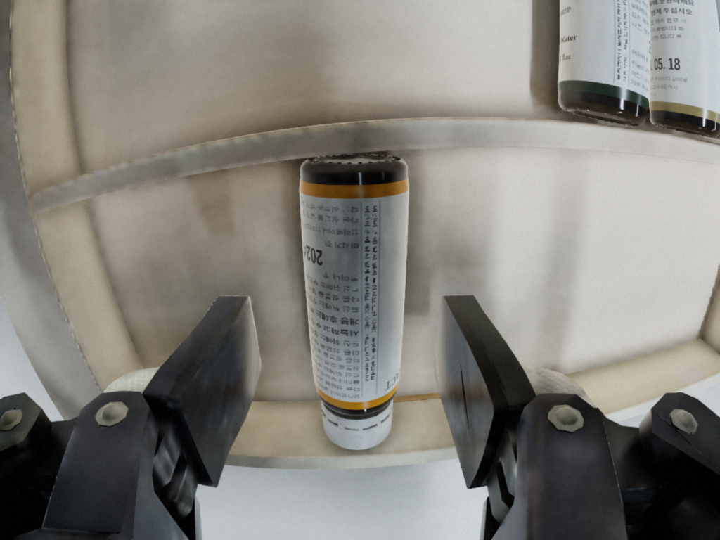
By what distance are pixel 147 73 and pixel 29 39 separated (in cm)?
4.2

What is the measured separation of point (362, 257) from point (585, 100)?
60mm

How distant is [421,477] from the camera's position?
5.47 inches

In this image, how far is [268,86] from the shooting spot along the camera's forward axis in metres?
0.079

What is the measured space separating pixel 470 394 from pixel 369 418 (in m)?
0.042

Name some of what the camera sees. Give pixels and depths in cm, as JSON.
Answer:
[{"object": "white-labeled bottle", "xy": [367, 367], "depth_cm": 8.1}]

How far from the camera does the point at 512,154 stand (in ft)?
0.279

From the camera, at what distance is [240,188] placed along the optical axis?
0.293 ft

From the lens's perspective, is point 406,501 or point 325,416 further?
point 406,501

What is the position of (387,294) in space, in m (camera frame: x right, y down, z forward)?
(0.006, 0.005, 0.076)

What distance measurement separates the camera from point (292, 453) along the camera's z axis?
9.7cm

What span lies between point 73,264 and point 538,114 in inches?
5.44

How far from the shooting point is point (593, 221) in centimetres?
9.1

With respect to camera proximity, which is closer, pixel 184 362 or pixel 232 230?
pixel 184 362

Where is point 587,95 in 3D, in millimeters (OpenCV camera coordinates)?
(49, -38, 61)

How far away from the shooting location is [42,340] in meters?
0.082

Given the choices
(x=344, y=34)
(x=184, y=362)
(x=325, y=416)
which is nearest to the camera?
(x=184, y=362)

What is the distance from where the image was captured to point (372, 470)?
0.136m
